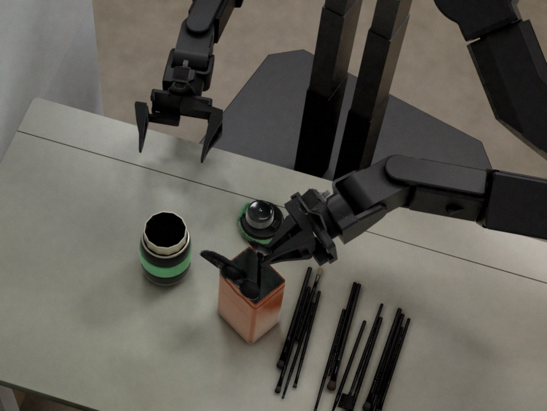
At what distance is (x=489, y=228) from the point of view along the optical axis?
1.60 metres

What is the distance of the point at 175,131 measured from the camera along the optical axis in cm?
284.5

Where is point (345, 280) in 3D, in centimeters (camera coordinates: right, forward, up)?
(11.8, 183.1, -12.3)

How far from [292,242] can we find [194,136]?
1.29 metres

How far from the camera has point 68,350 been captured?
1.73 m

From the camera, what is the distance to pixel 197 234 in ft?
6.08

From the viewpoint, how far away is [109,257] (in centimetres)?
182.1

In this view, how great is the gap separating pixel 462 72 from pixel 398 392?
1461mm

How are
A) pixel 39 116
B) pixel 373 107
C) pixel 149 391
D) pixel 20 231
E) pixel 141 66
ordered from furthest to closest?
pixel 141 66 → pixel 373 107 → pixel 39 116 → pixel 20 231 → pixel 149 391

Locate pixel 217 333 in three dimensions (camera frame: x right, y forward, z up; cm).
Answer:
(-8.9, 176.6, -20.3)

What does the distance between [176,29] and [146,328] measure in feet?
4.66

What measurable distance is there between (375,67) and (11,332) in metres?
0.80

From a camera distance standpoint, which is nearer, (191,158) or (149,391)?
(149,391)

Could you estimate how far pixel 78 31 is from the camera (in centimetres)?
212.7

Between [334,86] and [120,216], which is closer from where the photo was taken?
[120,216]

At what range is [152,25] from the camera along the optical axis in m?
3.02

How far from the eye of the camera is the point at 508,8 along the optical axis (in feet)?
5.15
